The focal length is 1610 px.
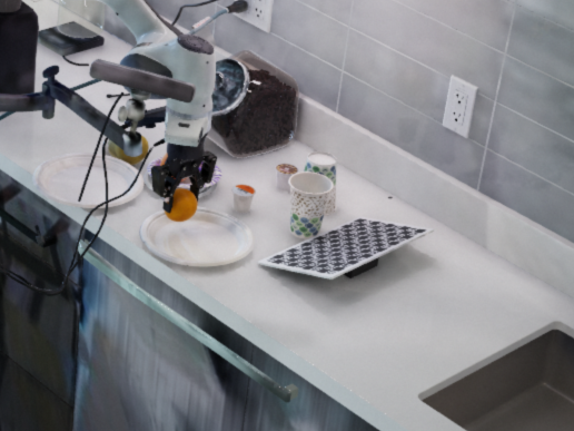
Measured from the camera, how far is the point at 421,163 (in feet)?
10.969

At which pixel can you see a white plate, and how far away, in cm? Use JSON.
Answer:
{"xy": [170, 243], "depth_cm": 314.6}

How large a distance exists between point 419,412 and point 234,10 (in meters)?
1.182

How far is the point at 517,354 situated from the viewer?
3022 millimetres

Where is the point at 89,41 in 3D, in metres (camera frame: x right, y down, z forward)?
(-0.471, -0.414, 3.856)

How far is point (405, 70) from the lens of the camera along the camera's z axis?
3.316 meters

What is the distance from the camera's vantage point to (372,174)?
344.6 cm

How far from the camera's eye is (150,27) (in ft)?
10.087

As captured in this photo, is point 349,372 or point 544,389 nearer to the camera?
point 349,372

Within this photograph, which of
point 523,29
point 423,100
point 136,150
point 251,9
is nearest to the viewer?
point 136,150

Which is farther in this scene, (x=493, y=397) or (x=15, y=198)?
(x=15, y=198)

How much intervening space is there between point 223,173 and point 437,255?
50.6 centimetres

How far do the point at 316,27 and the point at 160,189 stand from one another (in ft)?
2.007

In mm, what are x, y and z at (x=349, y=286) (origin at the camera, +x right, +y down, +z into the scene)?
(120, 136, 3087)

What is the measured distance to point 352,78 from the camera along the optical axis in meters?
3.433

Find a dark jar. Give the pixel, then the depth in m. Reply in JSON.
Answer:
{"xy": [264, 96], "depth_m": 3.437}

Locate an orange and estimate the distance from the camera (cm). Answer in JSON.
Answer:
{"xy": [188, 202], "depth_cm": 312.0}

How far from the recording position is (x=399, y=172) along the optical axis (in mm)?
3384

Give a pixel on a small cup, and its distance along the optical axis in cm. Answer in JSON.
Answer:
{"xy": [239, 195], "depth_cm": 325.3}

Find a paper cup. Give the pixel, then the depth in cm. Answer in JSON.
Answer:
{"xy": [304, 201], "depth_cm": 316.7}

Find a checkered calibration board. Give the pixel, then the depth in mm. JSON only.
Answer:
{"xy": [365, 248], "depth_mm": 3113}

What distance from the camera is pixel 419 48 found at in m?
3.270

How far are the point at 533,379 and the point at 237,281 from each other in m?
0.603
